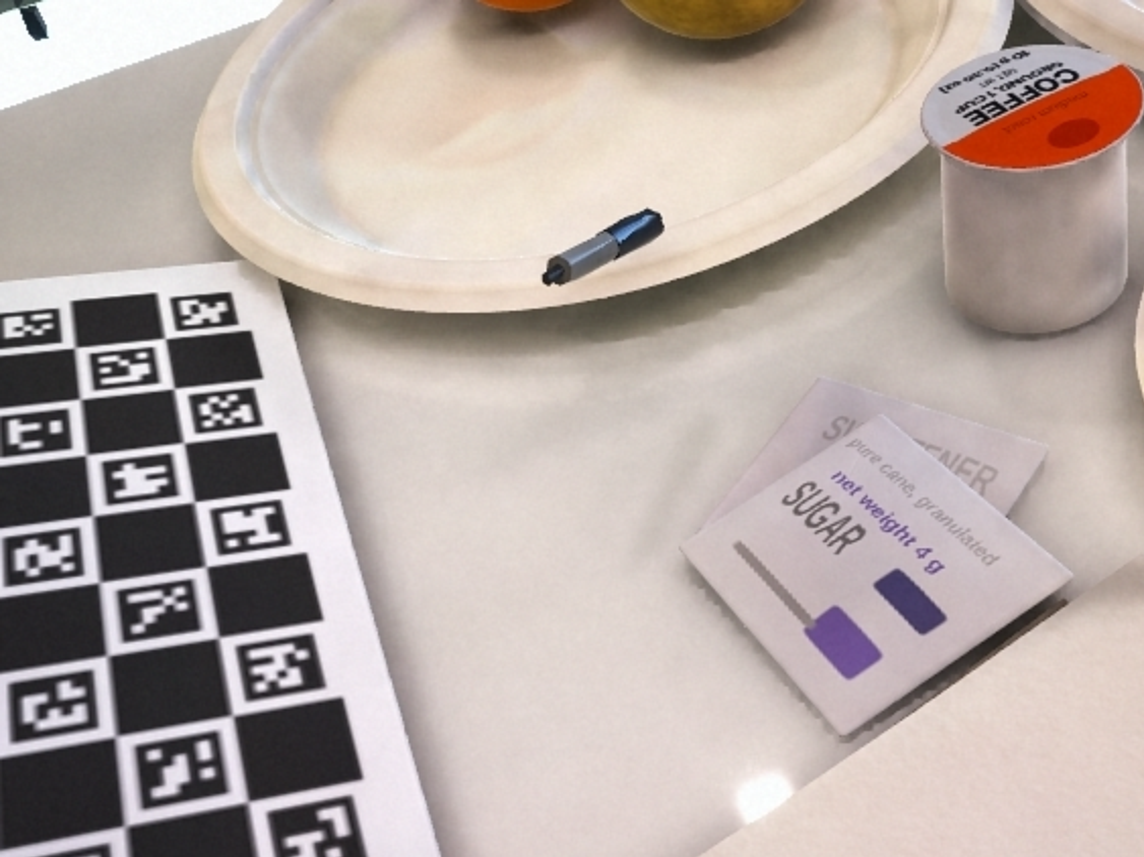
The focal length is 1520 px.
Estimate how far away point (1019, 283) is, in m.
0.31
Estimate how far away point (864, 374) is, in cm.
32.4
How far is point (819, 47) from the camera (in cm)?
41.3
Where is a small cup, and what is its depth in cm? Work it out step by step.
Location: (1021, 275)
Opposite edges: (1033, 44), (1033, 332)
Size in pixels = 332 − 44 = 288 px
Real size ≈ 5.9 cm
Distance from the camera = focal length × real size / size in pixels = 1520 × 5.9 / 288 = 31.1 cm
